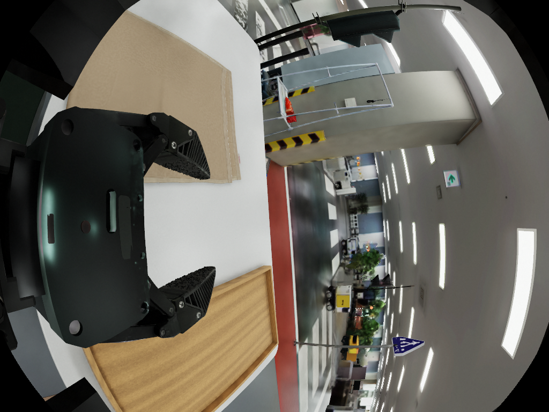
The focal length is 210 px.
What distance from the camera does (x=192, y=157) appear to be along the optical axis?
0.471 feet

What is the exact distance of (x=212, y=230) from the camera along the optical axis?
0.402m

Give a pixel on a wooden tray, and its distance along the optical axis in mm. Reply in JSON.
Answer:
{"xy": [226, 394], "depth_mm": 313}

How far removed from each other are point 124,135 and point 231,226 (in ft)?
1.340

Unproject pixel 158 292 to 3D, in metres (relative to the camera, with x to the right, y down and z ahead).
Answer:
(-0.064, 0.047, 0.095)

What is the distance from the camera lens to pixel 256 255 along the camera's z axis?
547 millimetres

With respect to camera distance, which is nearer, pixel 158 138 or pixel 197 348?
pixel 158 138

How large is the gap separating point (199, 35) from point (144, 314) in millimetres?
594

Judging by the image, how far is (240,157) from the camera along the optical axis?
0.526m

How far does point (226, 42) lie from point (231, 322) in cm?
77.2

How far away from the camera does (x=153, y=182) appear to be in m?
0.281

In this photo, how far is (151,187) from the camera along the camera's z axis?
0.283m

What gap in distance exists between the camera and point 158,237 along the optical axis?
28.5 centimetres

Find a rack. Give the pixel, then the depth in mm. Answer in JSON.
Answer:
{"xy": [280, 101], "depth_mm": 1893}

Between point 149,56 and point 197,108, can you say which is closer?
point 149,56

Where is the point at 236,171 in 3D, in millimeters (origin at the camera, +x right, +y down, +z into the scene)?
(-94, -84, 496)

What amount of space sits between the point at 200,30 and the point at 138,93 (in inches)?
12.35

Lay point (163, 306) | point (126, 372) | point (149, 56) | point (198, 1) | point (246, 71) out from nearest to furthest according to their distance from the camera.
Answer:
1. point (163, 306)
2. point (126, 372)
3. point (149, 56)
4. point (198, 1)
5. point (246, 71)

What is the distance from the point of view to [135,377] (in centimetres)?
17.5
